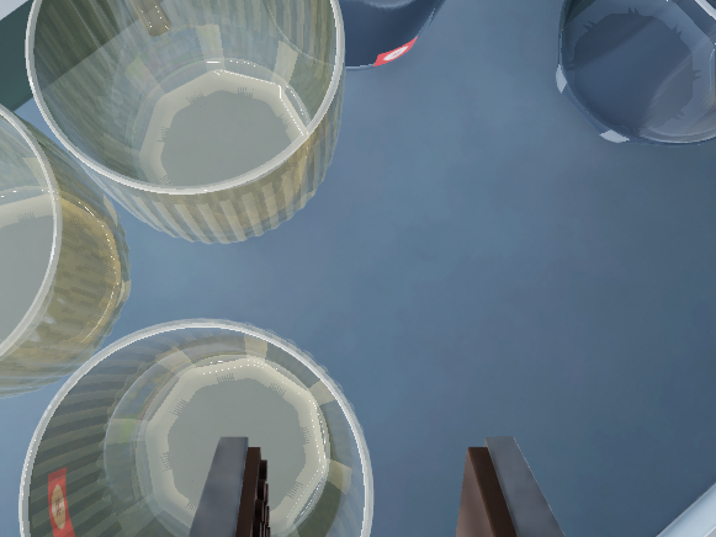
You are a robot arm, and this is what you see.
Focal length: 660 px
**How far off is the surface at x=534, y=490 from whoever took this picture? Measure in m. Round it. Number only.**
0.09

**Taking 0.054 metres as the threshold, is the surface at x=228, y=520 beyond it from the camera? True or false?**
True

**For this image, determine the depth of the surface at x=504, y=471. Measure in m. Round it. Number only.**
0.10

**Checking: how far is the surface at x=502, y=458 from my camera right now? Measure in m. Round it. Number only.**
0.10

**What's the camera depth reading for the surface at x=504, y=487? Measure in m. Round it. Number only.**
0.09

